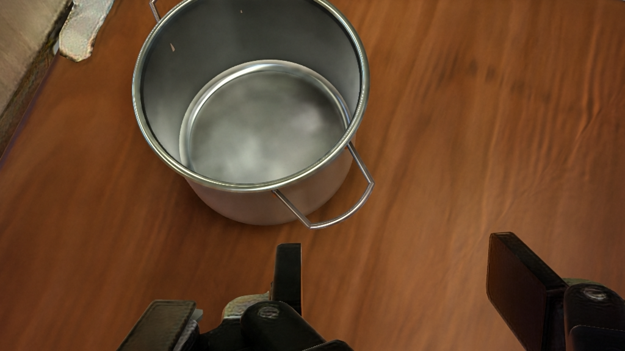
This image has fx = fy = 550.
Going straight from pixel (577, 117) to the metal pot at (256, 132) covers 6.6 inches.
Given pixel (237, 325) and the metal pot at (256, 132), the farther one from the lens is the metal pot at (256, 132).
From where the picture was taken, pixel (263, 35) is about 10.6 inches away.
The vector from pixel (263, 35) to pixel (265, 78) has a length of 1.2 inches.
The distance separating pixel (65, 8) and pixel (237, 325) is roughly 10.3 inches.
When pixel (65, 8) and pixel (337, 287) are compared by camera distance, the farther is pixel (65, 8).
